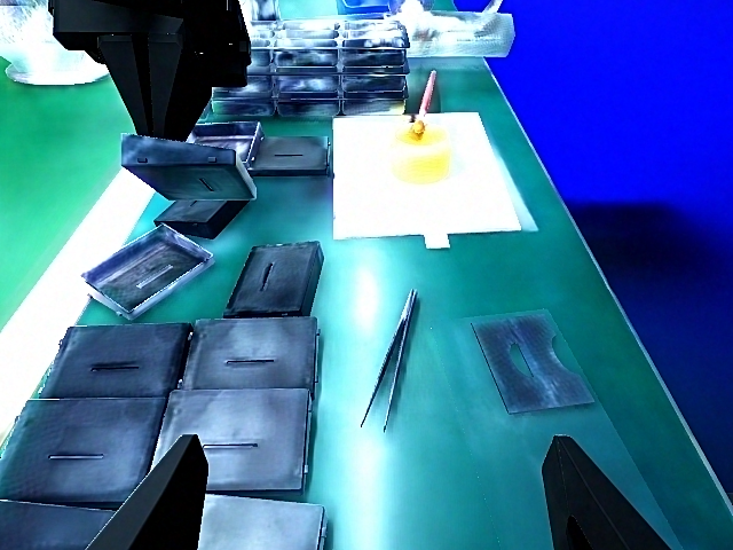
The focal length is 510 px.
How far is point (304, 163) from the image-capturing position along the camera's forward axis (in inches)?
19.75

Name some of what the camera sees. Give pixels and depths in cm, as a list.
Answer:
- tweezers [408, 309]: 34.9 cm
- white board [448, 210]: 45.0 cm
- open cover [147, 264]: 39.4 cm

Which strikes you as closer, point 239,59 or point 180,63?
point 180,63

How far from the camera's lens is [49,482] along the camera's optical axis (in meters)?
0.252

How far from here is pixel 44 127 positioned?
1.962ft

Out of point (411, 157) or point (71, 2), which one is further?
point (411, 157)

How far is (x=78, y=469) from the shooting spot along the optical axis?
256 millimetres

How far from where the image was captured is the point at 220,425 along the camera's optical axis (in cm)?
27.1

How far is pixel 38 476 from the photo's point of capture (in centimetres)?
25.4

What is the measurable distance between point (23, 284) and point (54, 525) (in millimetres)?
221

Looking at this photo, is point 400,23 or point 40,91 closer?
point 400,23

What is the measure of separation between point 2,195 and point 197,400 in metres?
0.354

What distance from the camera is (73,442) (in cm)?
26.5

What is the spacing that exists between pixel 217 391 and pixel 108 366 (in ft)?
0.246

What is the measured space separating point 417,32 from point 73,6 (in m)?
0.526

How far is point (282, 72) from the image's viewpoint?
0.579 meters

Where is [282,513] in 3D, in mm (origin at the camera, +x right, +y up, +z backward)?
(-39, -109, -233)

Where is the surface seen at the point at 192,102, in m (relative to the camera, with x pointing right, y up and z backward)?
(-0.112, 0.111, -0.327)
